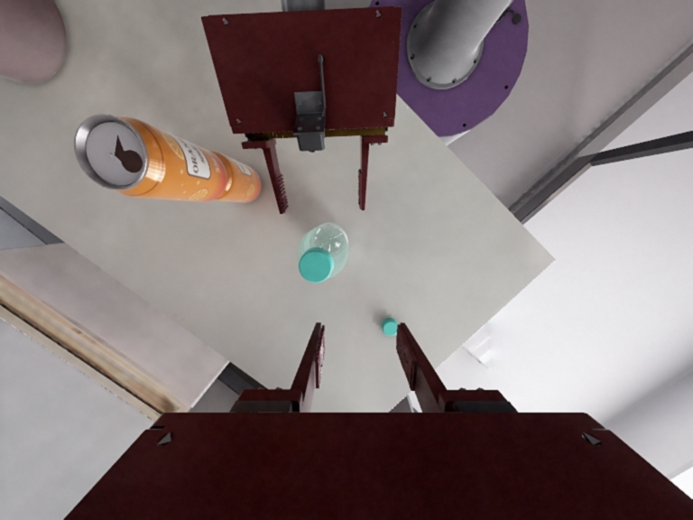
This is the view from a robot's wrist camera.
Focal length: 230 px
Estimate the left/right move needed to align the gripper with the clear bottle at (335, 241).
Options: 1 inch to the right | 1 inch to the left

1 inch to the left

Camera view: the spot at pixel (326, 312) left or right of the gripper?
Options: left | right

left

Along the approach direction, how far is the clear bottle at (335, 241) past the fingertips?
Options: 9 inches | 14 inches | 4 inches | 6 inches

4 inches

how far ahead of the gripper tips is the spot at pixel (218, 331) along its axis
Options: 7 inches | 10 inches | 15 inches | 21 inches

10 inches

In this picture, the spot at pixel (218, 331) is left of the gripper or right?
Options: left | right

left

left/right distance from the fingertips to the spot at pixel (398, 259)
Options: 4 inches to the left | 4 inches to the right

4 inches to the right

Point the gripper at the clear bottle at (335, 241): going by the camera picture, up or down?
Options: down | up

up

